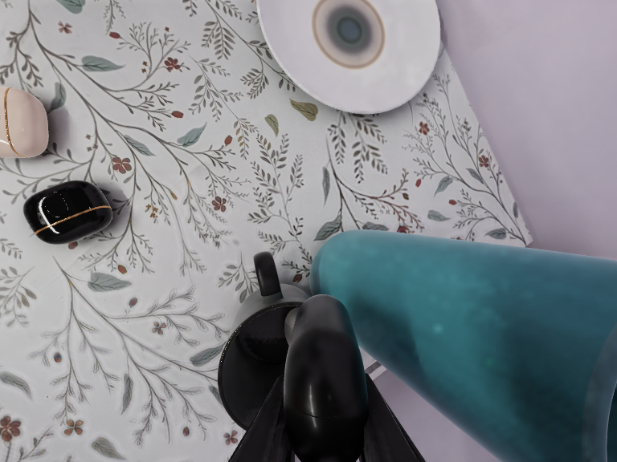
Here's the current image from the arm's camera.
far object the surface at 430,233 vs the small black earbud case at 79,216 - the surface at 430,233
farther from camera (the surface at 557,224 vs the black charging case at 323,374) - the surface at 557,224
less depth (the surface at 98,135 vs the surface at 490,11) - the surface at 98,135
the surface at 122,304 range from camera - 22.0 centimetres
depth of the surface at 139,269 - 22.4 centimetres
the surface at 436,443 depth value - 22.8 centimetres
